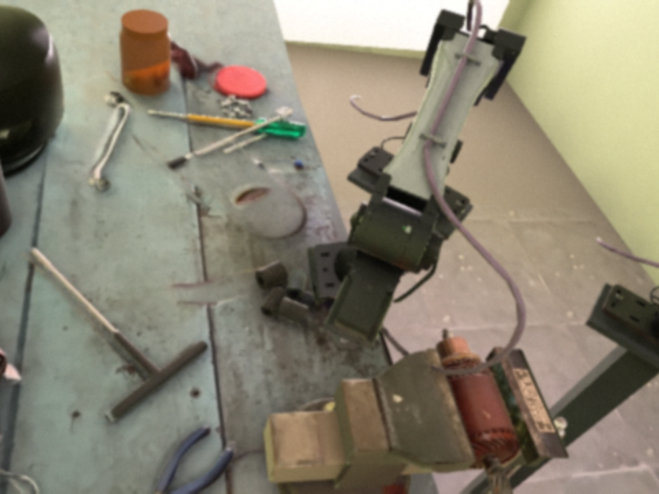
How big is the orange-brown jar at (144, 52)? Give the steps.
True size ~ 15.3 cm
Opposite edges: (144, 9), (144, 94)
Apparent size = 94 - 9 = 85 px
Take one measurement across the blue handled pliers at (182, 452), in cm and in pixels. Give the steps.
True size ~ 9.0 cm
Opposite edges: (155, 490), (203, 425)
Apparent size = sqrt((203 - 155)**2 + (490 - 425)**2) = 81 px
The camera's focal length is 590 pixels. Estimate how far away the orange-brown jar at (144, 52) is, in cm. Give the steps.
Depth = focal length * true size / apparent size = 590 * 15.3 / 85 = 106.2 cm
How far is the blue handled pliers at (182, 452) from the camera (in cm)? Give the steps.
Depth = focal length * true size / apparent size = 590 * 9.0 / 81 = 65.6 cm
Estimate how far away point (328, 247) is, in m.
0.73
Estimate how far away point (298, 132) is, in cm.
111.9
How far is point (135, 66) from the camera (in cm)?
110.0
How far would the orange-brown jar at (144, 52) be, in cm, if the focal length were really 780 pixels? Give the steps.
Depth = focal length * true size / apparent size = 780 * 15.3 / 85 = 140.4 cm
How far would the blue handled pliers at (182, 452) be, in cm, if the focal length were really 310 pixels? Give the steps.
Depth = focal length * true size / apparent size = 310 * 9.0 / 81 = 34.4 cm
